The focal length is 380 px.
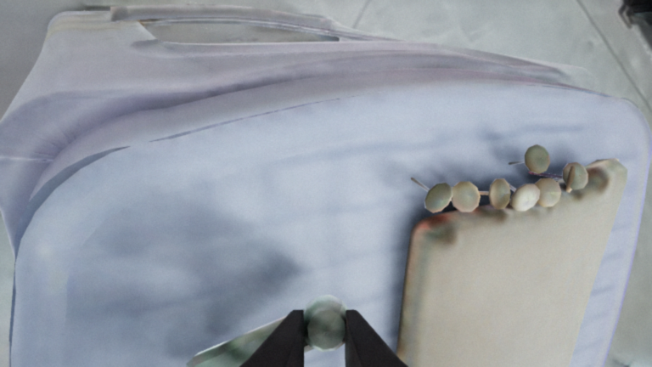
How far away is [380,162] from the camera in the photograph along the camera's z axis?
0.417 ft

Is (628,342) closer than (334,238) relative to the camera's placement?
No

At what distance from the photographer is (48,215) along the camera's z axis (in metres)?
0.092

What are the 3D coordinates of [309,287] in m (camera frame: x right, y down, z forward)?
(-0.006, 0.035, 0.129)

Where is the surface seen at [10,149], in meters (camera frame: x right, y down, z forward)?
(-0.094, -0.010, 0.113)

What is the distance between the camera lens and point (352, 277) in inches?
5.35

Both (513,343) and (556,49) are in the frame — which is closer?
(513,343)

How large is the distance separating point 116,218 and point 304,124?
5.7 cm

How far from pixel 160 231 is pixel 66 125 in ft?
0.167

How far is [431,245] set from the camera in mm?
124

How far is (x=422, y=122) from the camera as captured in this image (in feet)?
0.427

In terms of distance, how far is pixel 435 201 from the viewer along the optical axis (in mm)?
115

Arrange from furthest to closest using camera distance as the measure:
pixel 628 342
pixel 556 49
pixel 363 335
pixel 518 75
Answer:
pixel 628 342
pixel 556 49
pixel 518 75
pixel 363 335

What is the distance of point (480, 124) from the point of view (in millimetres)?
141

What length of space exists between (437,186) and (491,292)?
5.5 centimetres

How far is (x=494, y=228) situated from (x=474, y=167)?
29 mm

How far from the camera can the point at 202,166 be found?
0.102 metres
